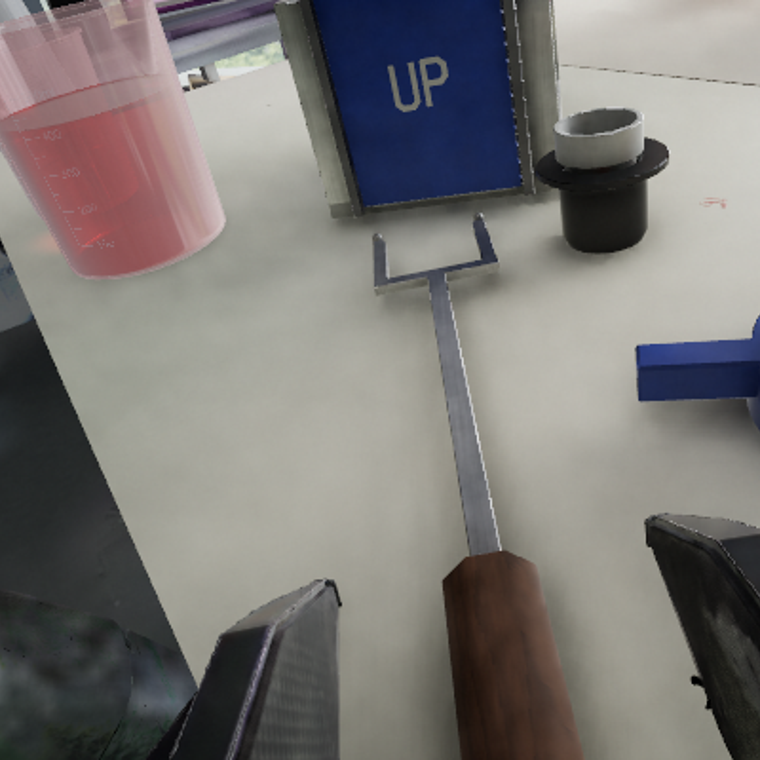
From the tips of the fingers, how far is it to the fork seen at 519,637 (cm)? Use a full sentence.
Right now, the fork seen at 519,637 is 2.5 cm from the gripper tips.
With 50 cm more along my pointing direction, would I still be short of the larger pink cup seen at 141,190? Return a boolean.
false
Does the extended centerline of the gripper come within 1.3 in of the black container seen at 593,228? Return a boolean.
false
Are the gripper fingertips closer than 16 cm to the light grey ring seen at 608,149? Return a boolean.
false
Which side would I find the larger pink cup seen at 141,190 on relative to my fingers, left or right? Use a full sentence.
The larger pink cup seen at 141,190 lies to the gripper's left.
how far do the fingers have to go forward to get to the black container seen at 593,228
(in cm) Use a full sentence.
The approach depth from the fingertips to the black container seen at 593,228 is about 18.3 cm.
